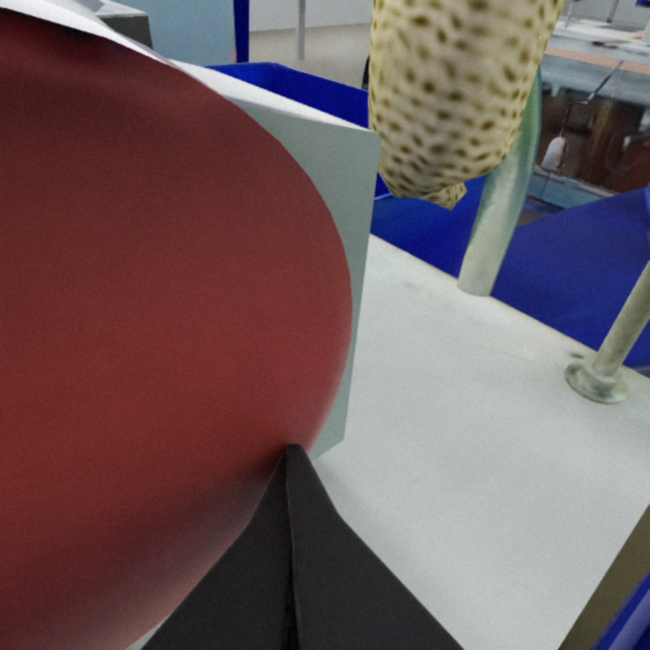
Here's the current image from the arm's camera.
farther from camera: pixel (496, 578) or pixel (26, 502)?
pixel (496, 578)

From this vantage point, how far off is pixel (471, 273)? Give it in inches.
12.4 inches

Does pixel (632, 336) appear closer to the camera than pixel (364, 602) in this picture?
no

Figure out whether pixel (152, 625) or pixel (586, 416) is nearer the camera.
pixel (152, 625)

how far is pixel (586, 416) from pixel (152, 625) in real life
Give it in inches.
12.4 inches

